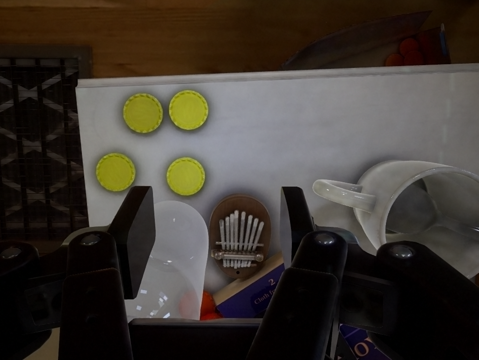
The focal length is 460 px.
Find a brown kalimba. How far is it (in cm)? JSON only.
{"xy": [236, 253], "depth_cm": 37.8}
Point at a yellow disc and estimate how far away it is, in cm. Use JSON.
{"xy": [111, 170], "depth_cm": 38.4}
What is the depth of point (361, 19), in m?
0.97
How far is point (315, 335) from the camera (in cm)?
7.9
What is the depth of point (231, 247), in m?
0.38
